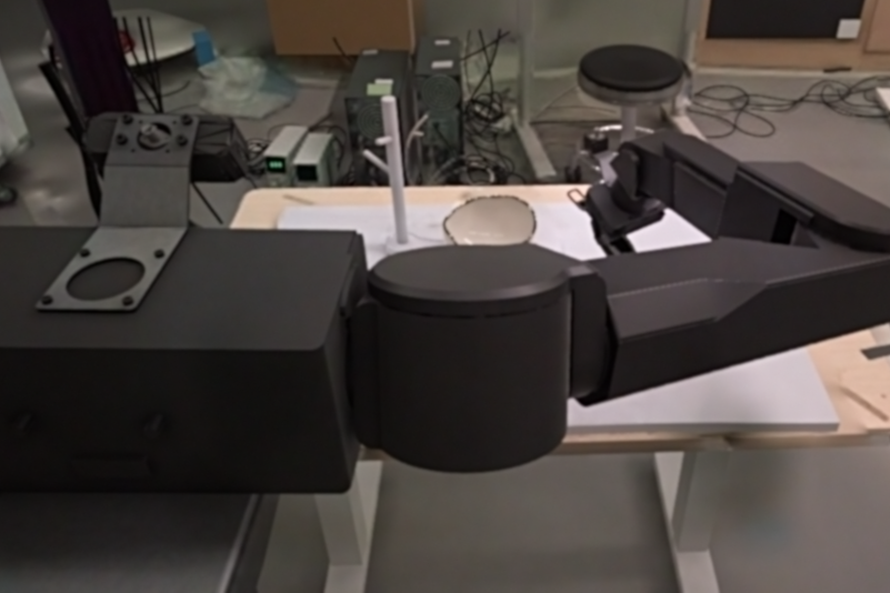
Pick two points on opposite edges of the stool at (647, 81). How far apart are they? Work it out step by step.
True size ≈ 28.7 cm
Endpoints: (596, 99), (683, 69)
Size in the image = √((683 − 596)² + (99 − 69)²) = 92 px
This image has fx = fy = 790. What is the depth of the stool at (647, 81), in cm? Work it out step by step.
Distance from the camera = focal length × true size / size in the image = 790 × 28.7 / 92 = 246.4 cm
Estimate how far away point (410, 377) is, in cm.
42.9
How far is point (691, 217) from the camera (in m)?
0.841
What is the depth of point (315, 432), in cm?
43.3
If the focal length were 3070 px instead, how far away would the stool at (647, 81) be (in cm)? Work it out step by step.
Distance from the camera = focal length × true size / size in the image = 3070 × 28.7 / 92 = 957.7 cm
